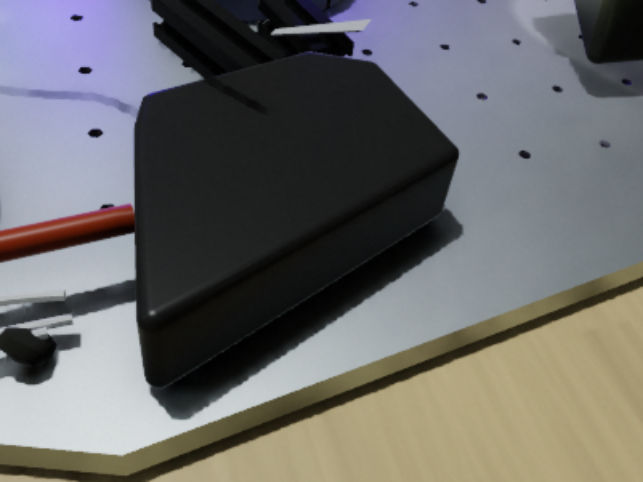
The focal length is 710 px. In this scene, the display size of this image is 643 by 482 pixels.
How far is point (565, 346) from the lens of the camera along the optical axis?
0.231m

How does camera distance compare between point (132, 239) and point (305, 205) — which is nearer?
point (305, 205)

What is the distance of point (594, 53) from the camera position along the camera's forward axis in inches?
11.93

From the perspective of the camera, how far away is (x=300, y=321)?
21.4 cm

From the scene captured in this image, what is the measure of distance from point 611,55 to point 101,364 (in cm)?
24.5

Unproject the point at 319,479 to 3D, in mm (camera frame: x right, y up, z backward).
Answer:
(0, -64, -193)

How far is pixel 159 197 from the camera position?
19.8 cm

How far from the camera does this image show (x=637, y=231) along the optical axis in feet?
0.840

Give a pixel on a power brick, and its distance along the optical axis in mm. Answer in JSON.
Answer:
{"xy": [279, 231], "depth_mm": 194}

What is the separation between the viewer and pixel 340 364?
205mm

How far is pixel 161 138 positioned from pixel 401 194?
2.91 inches

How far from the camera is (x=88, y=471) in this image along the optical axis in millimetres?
189

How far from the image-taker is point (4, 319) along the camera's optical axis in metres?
0.206

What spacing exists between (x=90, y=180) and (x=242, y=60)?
0.071m

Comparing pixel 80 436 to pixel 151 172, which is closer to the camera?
pixel 80 436

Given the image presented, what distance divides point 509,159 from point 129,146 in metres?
0.145

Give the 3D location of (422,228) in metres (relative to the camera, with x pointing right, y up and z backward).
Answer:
(0.035, 0.005, -0.246)

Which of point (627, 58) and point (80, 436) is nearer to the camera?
point (80, 436)
